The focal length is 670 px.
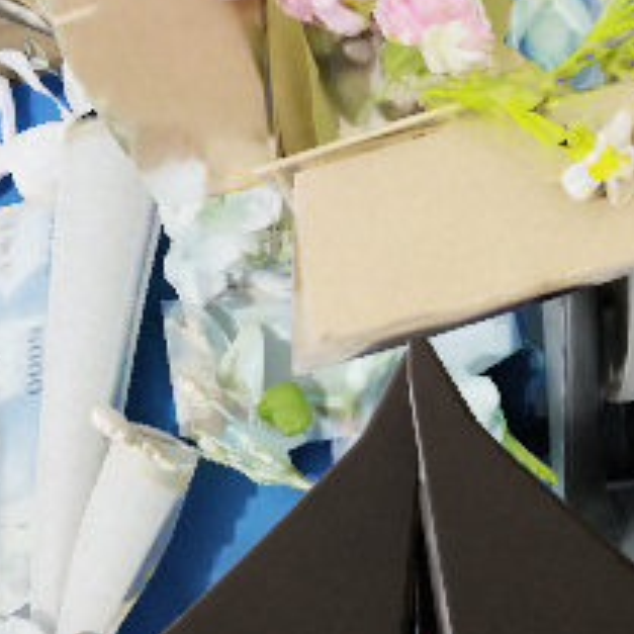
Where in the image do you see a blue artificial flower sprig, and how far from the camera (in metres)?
(265, 459), 0.268 metres

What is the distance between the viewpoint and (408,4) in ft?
0.70

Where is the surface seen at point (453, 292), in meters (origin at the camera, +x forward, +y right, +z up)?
(0.173, 0.035, 0.006)

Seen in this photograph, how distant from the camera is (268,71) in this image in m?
0.24

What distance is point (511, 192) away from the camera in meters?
0.19

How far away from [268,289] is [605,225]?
0.17 metres

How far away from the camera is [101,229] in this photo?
0.969 feet

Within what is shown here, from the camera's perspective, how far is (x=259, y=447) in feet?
0.88

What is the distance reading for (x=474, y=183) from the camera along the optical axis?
0.19 meters

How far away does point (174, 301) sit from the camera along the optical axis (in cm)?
32.3

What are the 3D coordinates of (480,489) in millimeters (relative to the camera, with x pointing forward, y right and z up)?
(64, 16, -17)

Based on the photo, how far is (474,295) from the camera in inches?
6.71

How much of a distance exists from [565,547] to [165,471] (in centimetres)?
21.3
